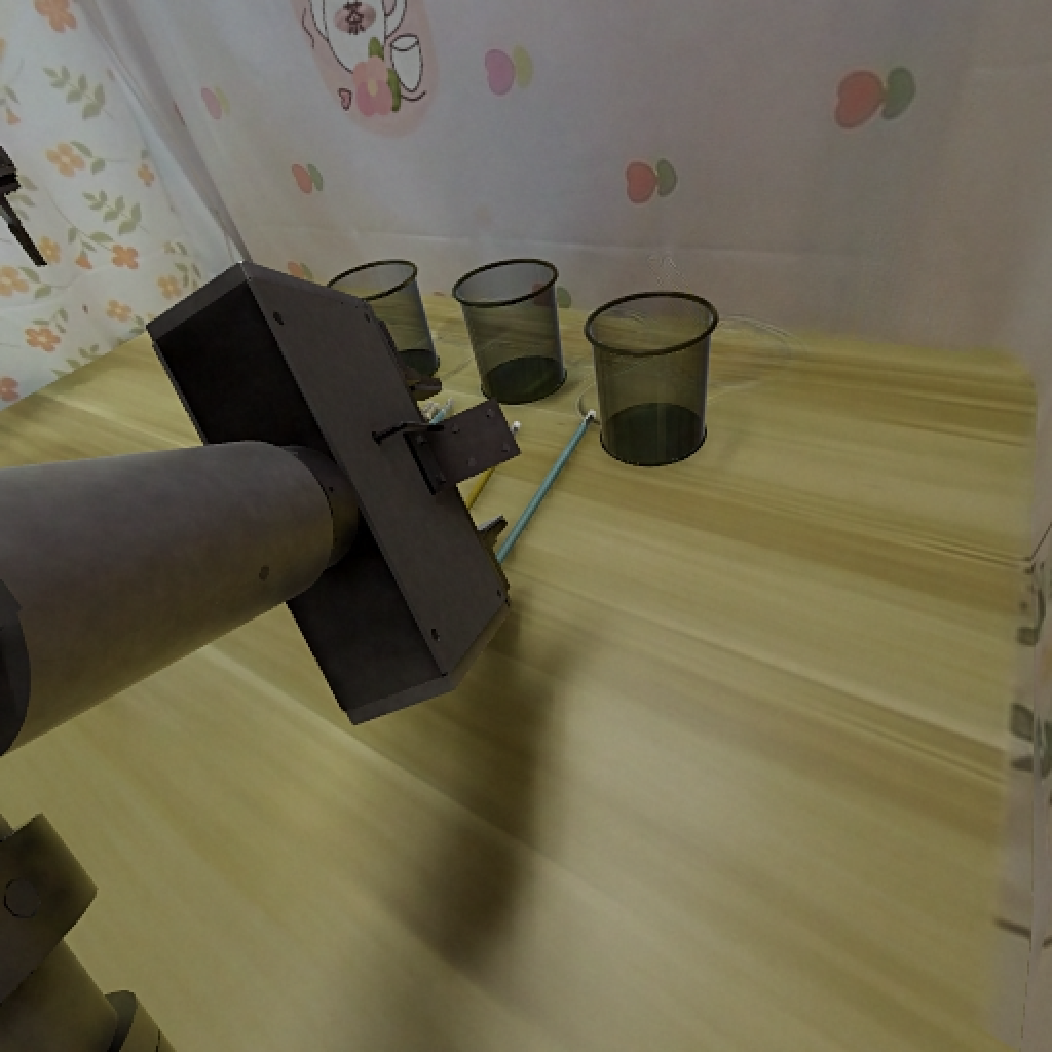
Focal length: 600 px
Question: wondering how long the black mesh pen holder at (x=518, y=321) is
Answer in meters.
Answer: About 0.130 m.

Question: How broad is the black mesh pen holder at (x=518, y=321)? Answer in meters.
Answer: About 0.078 m.

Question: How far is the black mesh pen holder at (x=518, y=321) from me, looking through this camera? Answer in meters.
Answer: About 0.495 m.

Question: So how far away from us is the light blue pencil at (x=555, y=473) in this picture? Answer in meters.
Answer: About 0.461 m.

